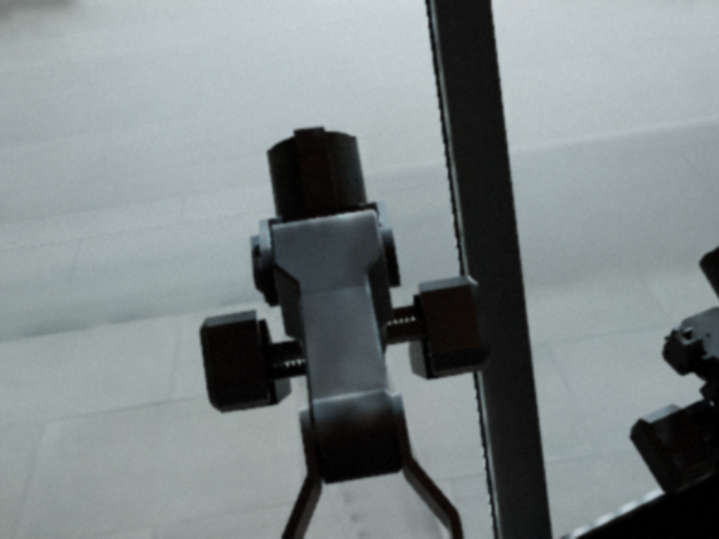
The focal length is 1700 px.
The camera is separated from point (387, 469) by seventy-nine centimetres.
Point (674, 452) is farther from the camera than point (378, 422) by fifty-two centimetres.
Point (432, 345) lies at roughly one hundred eleven centimetres from the camera.
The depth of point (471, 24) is one hundred fifty-one centimetres.
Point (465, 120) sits one hundred fifty-four centimetres from the camera.
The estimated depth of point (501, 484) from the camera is one hundred sixty-eight centimetres.
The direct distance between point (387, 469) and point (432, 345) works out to thirty-two centimetres.
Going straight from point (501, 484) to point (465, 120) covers thirty-seven centimetres.
